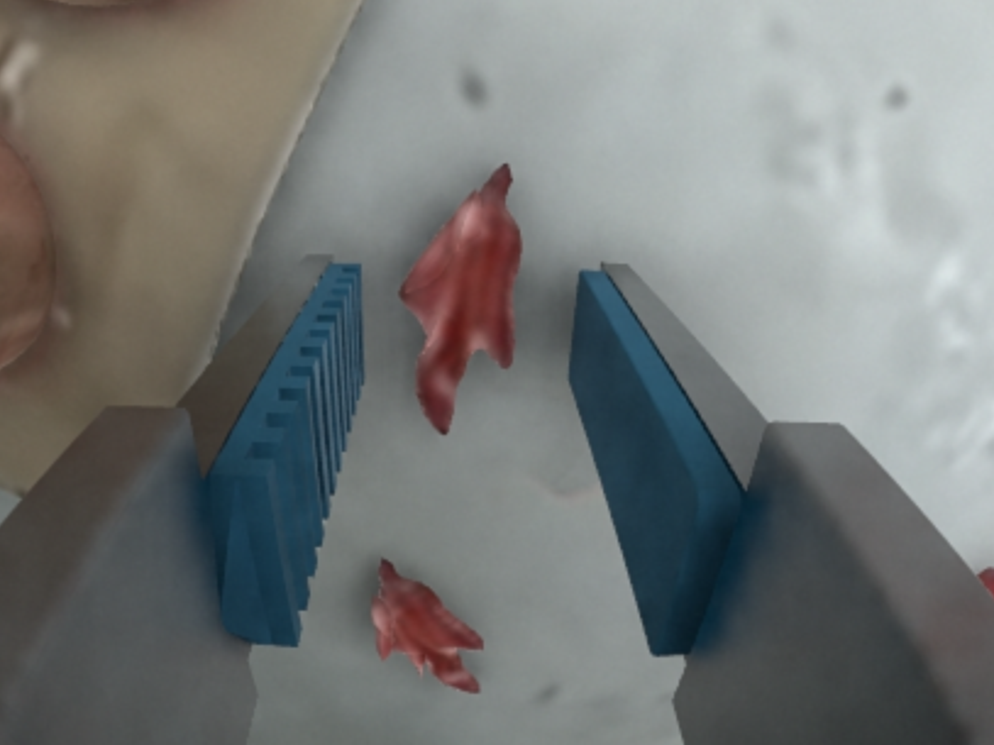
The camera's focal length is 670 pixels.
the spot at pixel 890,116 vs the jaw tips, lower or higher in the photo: Higher
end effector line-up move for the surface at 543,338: Right: 0.011 meters, down: 0.005 meters
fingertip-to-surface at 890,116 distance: 0.068 meters
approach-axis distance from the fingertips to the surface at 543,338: 0.005 meters
